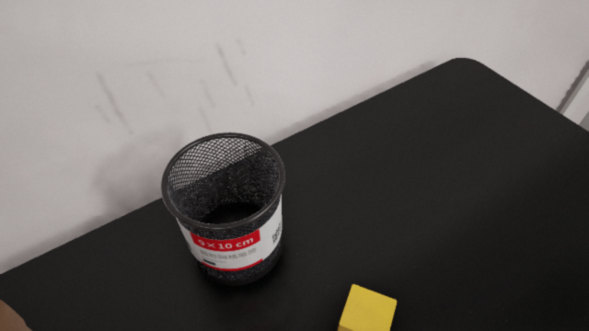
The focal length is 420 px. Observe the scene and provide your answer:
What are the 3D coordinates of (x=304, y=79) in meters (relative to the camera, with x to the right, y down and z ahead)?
(0.011, -0.096, 0.467)

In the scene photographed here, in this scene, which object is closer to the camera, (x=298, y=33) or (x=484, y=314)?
(x=484, y=314)

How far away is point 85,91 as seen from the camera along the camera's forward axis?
331 millimetres

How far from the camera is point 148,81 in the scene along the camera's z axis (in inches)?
14.05

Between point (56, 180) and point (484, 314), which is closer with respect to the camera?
point (484, 314)

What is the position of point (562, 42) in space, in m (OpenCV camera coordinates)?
(0.530, -0.243, 0.827)

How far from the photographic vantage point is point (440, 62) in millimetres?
611

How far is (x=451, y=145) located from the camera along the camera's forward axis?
18.09 inches

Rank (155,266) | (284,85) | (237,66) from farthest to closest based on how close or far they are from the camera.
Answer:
(284,85) → (237,66) → (155,266)

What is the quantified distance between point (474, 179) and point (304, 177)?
0.572 feet

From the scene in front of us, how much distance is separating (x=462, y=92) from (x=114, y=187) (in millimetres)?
414

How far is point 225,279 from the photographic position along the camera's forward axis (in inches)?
13.66

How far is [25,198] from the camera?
36.4 cm

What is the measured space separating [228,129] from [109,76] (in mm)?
143

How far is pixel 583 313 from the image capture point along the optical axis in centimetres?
34.1

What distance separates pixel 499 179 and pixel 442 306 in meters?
0.159

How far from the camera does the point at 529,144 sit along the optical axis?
460 millimetres
